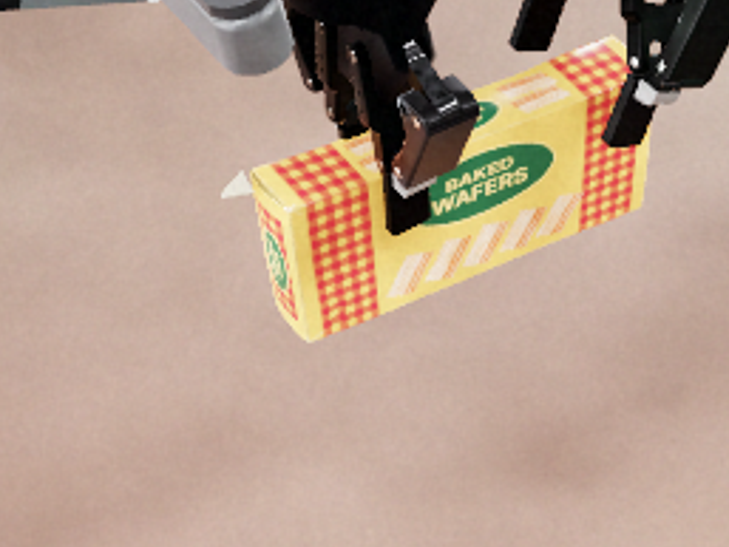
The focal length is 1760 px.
Q: From where this photo was taken, how far away is the surface at [24, 69] (cm)? Just the number.
A: 136.2
Q: Which sits closer to the camera, the surface at [97, 389] or the surface at [438, 18], in this frame?
A: surface at [97, 389]
Q: whether the surface at [398, 131] is farther from the viewer than the surface at [188, 208]
Answer yes or no.
A: no
